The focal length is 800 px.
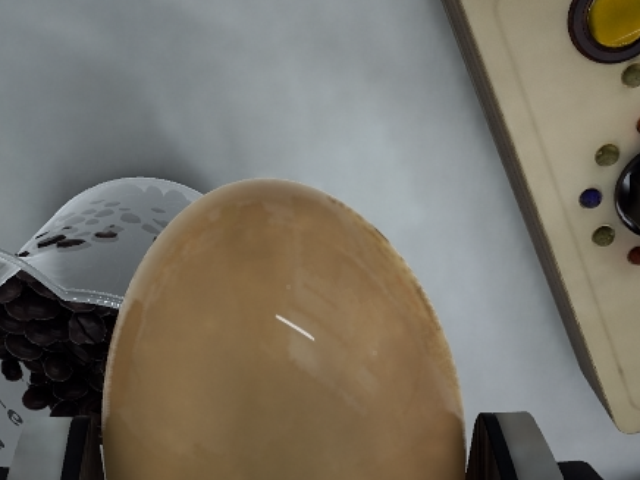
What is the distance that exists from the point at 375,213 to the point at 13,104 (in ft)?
0.363

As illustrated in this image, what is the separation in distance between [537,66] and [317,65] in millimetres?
62

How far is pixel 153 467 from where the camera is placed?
0.271 ft

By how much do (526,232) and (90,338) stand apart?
0.441ft

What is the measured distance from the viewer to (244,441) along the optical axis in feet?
0.256

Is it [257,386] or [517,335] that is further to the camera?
[517,335]

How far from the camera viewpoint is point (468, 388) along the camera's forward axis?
27.7cm

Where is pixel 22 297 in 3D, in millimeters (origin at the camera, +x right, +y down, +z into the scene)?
(-73, 14, 197)

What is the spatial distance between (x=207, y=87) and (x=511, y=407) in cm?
15.1

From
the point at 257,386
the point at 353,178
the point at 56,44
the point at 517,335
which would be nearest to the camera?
the point at 257,386

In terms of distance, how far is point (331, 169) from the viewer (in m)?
0.240

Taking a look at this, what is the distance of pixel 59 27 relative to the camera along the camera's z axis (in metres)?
0.219

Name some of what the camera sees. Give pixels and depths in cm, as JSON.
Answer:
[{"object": "coffee bean", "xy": [24, 347], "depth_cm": 20.3}]

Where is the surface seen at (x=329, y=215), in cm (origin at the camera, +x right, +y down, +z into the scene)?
(0.1, -0.3, 8.7)

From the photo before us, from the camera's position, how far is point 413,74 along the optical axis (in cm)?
22.8

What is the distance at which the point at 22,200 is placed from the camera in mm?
242

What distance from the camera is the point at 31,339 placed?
20.2cm

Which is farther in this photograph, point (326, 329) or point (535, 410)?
point (535, 410)
